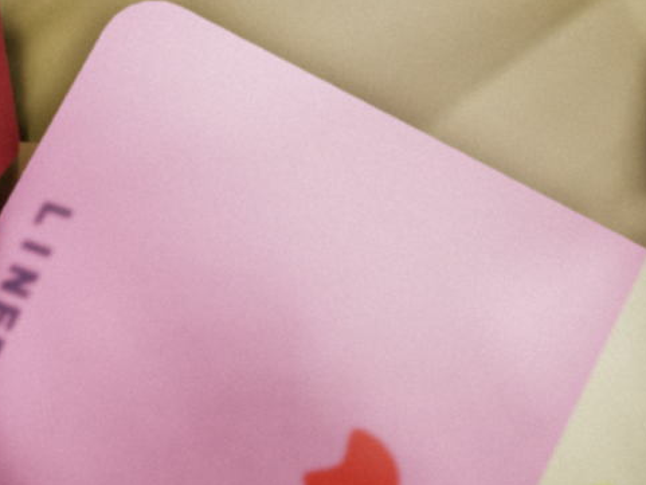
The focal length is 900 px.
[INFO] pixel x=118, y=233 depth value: 10 cm
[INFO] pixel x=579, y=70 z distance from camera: 11 cm
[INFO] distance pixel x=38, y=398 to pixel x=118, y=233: 2 cm
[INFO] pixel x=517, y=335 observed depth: 10 cm
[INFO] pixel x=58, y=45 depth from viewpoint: 11 cm
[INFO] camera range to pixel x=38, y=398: 10 cm
